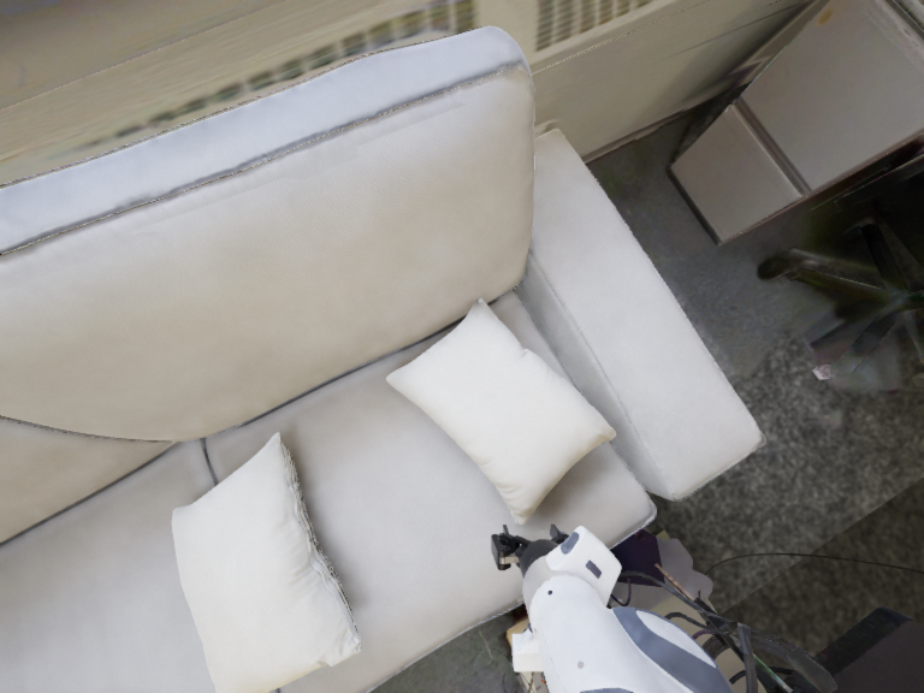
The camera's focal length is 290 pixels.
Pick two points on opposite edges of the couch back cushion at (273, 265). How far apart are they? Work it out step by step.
Real size ≈ 46.0 cm
Edge pixels: (219, 114), (316, 384)
Size in pixels = √((316 - 219)² + (384 - 114)²) = 287 px
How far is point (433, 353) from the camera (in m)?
0.602
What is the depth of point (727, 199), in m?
1.085
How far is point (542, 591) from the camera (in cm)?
34.0
